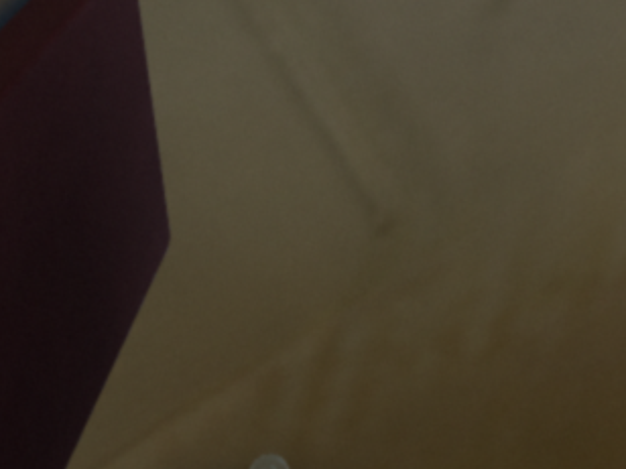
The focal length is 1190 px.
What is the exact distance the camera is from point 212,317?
0.20m

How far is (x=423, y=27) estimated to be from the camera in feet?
0.62

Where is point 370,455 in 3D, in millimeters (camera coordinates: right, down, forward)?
(11, 40, 217)

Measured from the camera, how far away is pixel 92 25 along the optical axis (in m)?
0.07

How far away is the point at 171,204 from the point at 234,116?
0.056 ft

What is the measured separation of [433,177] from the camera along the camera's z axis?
0.20m

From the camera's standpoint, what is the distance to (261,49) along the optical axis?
7.33 inches

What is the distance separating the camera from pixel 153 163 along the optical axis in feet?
0.26

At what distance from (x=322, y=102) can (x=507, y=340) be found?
2.26 inches

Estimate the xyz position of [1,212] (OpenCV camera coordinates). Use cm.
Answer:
(-1.4, -0.1, 5.6)

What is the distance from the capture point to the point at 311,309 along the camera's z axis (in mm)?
204

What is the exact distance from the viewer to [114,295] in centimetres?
7.3

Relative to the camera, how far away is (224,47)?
0.18 meters

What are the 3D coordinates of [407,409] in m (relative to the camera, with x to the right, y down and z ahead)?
(0.017, 0.031, 0.215)
